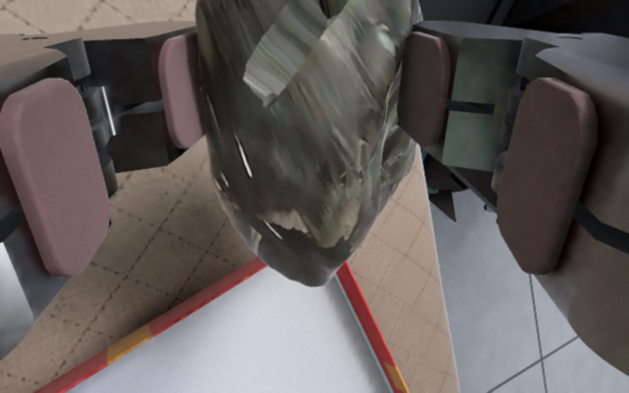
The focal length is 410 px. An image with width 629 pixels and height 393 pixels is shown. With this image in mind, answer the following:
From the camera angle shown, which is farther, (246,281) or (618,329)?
(246,281)

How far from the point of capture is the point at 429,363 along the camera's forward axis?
0.359 metres

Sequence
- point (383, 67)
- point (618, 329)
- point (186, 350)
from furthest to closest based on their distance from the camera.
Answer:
point (186, 350) > point (383, 67) > point (618, 329)

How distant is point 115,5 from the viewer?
0.821 feet

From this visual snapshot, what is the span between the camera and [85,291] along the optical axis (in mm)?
243

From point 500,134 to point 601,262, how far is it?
0.054 meters

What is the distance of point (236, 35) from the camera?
104mm

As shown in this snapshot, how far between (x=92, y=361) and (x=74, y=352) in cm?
1.9

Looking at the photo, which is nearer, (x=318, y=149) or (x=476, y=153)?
(x=476, y=153)

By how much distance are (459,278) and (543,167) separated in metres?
0.923

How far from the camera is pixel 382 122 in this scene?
0.132m

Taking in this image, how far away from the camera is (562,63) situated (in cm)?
6.5

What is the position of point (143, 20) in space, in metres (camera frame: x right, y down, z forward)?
(-0.105, -0.109, 0.257)

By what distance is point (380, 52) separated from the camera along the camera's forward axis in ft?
0.407

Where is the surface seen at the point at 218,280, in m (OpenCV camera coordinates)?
(-0.064, 0.056, 0.276)

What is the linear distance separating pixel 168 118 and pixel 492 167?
0.086 metres

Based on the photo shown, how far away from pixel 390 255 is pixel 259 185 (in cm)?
22.9

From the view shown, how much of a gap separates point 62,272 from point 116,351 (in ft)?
0.626

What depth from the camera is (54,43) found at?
7.9cm

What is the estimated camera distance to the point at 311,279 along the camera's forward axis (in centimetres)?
16.5

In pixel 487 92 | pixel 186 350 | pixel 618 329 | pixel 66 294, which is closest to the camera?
pixel 618 329

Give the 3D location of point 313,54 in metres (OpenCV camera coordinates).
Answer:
(0.000, -0.041, 0.120)

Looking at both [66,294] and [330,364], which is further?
[330,364]
